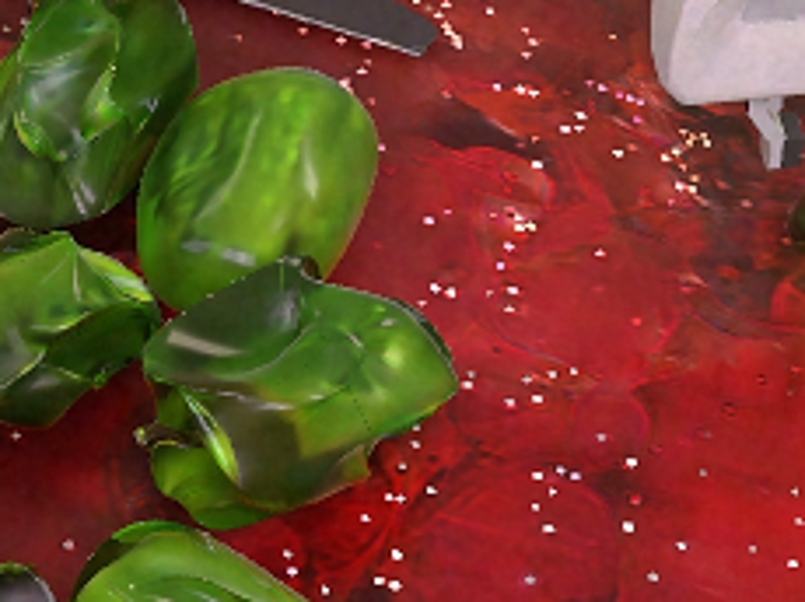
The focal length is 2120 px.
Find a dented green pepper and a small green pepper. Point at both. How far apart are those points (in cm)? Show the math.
Dented green pepper: at (313, 376), depth: about 73.3 cm
Small green pepper: at (40, 341), depth: about 74.5 cm
Difference in the image plane: about 9.8 cm
Depth difference = 74.5 - 73.3 = 1.2 cm
Distance = sqrt(difference in the image plane^2 + depth difference^2) = sqrt(9.8^2 + 1.2^2) = 9.9 cm
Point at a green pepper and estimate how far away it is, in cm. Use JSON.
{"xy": [127, 61], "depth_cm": 85.2}
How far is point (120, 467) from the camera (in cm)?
77.1
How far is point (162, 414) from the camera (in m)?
0.740
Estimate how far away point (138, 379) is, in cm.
80.4
